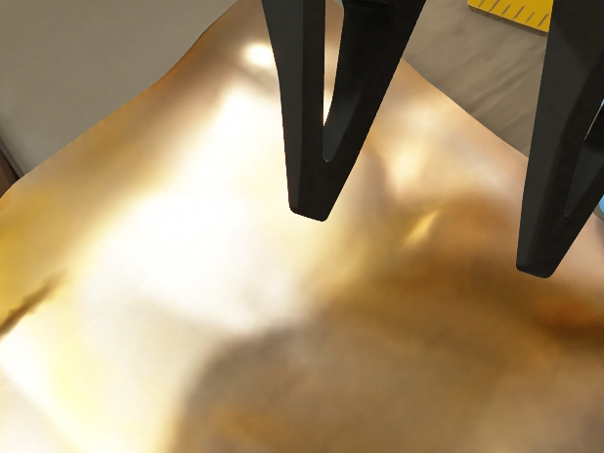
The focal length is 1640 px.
depth check: the point at 227,227 vs the point at 509,448, which is farther
=> point at 227,227
Is the camera more than 100 cm away from the point at 405,409? Answer yes or no.
=> no
Tell me if the point at 444,368 is nearer to the camera than 100 cm. Answer yes or no.
=> yes
I need to know if the point at 158,139 is closer than 50 cm to the camera. Answer yes or no.
=> no
The point at 570,17 is how far from the camera (centimeters)?
=> 35.0
How far is the point at 70,448 from where the picture was taken (centimeters)?
=> 65.3
